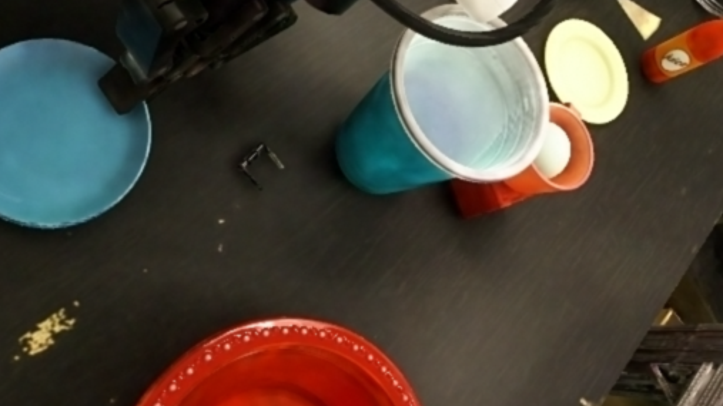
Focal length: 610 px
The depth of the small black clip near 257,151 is 38.4 centimeters.
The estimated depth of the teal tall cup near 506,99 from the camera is 36.1 centimeters.
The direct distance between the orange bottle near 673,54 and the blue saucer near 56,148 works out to 50.5 centimeters.
